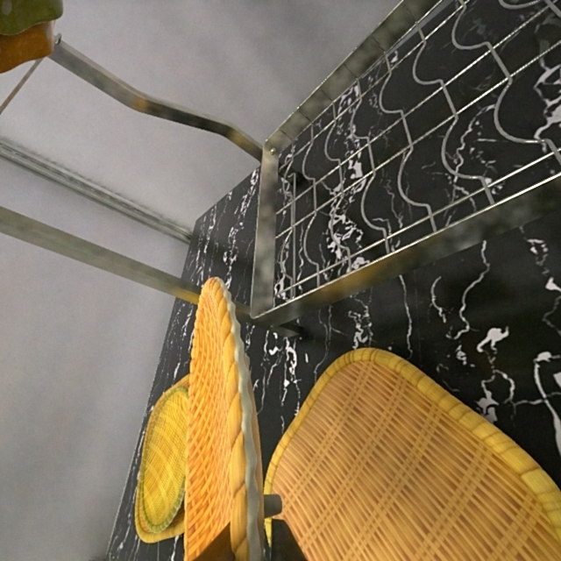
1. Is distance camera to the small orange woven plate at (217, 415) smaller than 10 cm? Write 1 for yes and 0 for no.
0
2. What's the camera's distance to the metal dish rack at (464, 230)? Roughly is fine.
20 cm.
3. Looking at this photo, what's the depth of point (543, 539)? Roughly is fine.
16 cm.
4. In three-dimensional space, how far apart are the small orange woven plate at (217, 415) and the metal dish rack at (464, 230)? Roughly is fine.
19 cm.
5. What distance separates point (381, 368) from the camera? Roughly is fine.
26 cm.
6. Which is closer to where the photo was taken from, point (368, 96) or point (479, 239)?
Point (479, 239).
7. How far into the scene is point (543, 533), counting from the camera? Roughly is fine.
16 cm.
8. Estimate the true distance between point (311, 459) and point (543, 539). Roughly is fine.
17 cm.
